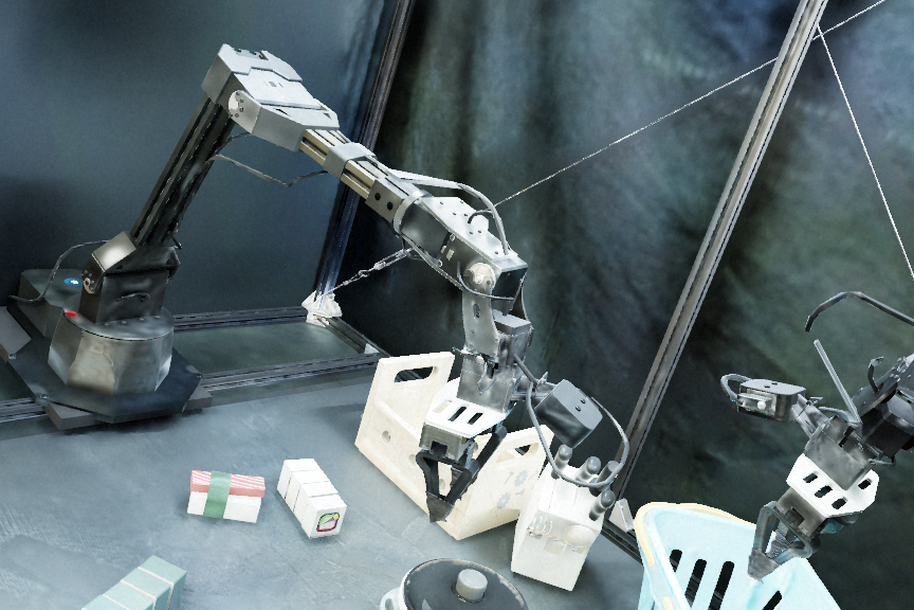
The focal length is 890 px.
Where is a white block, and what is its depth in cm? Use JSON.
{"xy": [333, 507], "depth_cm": 93.6}
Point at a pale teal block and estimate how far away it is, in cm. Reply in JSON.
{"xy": [115, 595], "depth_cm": 73.3}
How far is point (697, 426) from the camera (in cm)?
104.9
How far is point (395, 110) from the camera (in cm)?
134.6
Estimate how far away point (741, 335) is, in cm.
100.7
